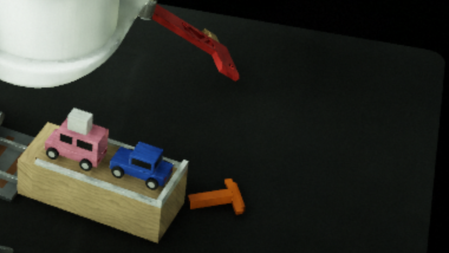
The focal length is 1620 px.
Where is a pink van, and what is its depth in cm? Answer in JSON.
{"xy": [82, 138], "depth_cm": 180.7}
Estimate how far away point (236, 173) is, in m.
1.920
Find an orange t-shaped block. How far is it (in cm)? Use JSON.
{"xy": [216, 198], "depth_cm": 186.3}
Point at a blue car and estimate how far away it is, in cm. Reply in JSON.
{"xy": [147, 167], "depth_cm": 179.8}
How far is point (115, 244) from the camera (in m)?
1.816
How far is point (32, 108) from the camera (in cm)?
199.4
